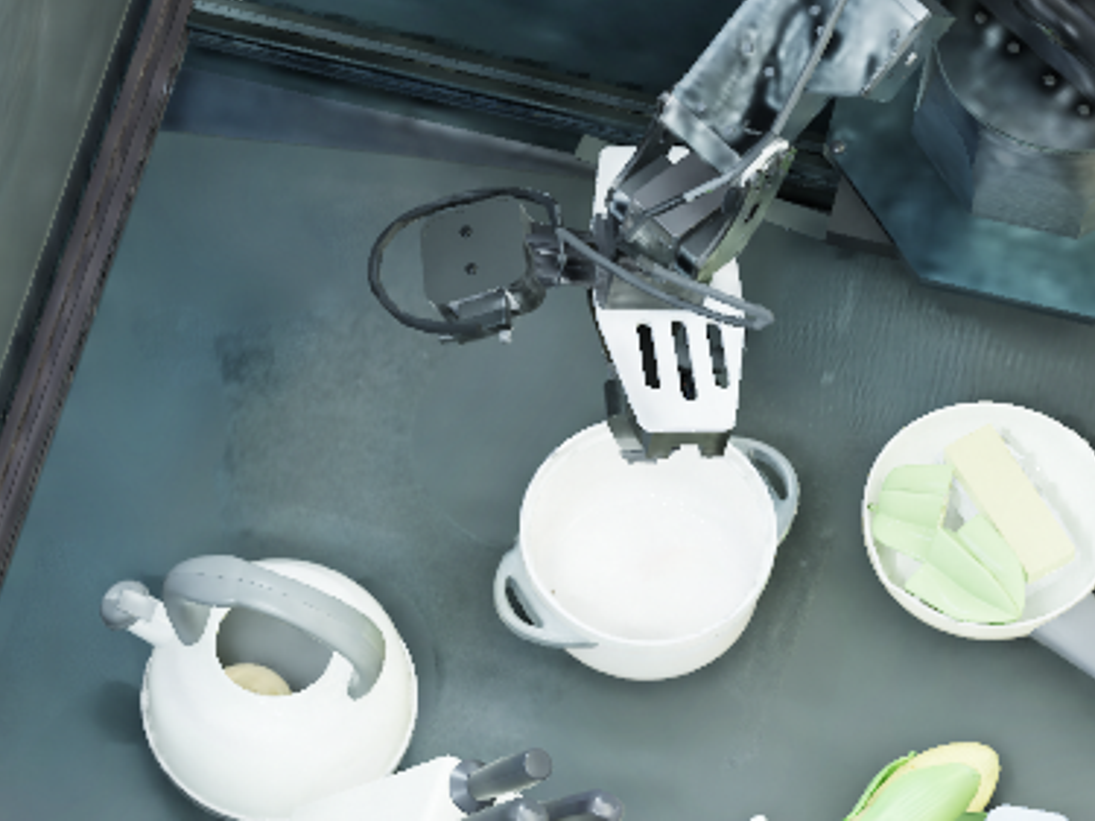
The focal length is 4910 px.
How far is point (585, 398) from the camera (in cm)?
232.0
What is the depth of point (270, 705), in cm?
216.1
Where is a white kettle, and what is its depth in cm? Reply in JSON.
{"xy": [305, 758], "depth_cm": 216.9}
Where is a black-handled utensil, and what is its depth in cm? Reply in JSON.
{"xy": [468, 796], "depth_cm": 207.2}
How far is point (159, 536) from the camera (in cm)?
227.7
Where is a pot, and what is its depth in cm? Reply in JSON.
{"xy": [678, 594], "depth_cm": 226.8}
